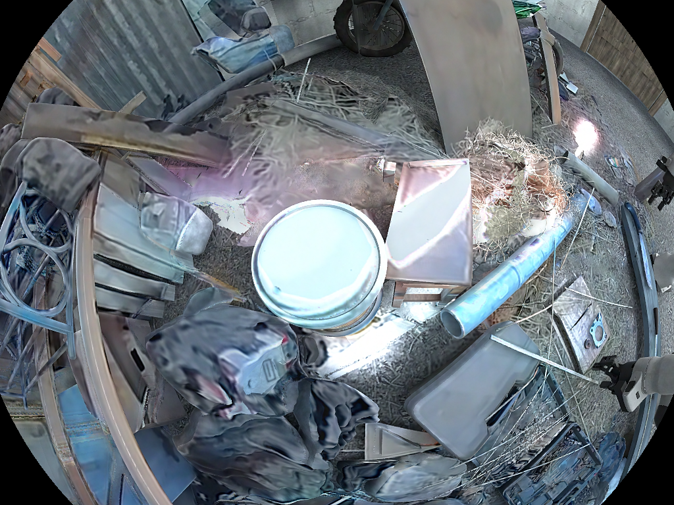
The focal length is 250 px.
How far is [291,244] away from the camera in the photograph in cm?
36.4

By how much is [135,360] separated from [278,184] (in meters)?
0.711

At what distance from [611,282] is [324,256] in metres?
1.040

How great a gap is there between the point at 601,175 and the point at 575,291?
0.692 meters

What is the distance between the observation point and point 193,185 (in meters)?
0.831

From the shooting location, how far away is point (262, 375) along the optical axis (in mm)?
517

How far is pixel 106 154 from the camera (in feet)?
1.555

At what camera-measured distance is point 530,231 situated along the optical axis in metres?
0.523

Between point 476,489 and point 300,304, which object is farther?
point 476,489

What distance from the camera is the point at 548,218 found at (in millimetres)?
481

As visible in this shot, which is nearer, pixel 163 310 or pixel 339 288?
pixel 339 288

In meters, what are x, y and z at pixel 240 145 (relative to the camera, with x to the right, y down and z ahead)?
(-0.327, -0.363, 0.760)

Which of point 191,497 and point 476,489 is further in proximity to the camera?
point 191,497

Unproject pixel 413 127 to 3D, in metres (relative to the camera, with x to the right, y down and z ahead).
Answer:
(0.229, -0.373, 0.666)

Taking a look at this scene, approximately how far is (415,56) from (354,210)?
121.3 cm

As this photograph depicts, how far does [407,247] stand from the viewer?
420 mm

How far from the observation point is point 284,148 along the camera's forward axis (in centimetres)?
70.8
